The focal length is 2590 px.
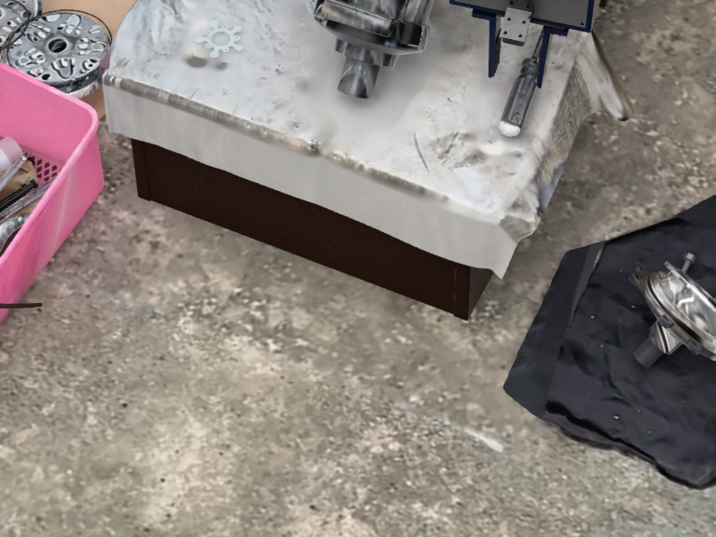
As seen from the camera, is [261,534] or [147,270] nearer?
[261,534]

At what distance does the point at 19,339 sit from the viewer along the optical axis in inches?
117.31

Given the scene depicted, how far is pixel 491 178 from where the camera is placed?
2804mm

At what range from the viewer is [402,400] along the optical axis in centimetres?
292.7

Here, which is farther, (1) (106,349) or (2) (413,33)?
(1) (106,349)

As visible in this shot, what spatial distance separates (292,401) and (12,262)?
1.164ft

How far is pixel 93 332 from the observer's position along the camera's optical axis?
2.98 meters

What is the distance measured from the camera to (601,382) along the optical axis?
9.624 ft

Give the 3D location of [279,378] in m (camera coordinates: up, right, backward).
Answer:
(-0.126, -0.090, -2.945)

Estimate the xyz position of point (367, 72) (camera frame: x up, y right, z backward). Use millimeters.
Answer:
(215, 11, -2831)

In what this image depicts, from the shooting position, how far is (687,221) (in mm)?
3068

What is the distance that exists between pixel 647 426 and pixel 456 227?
0.32m

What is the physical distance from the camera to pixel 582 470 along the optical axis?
287.0 cm

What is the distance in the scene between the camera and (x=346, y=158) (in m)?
2.82

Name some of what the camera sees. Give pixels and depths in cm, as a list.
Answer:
- screwdriver (521, 86): 284.9 cm

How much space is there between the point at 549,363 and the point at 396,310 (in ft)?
0.62

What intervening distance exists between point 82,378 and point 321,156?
1.266ft
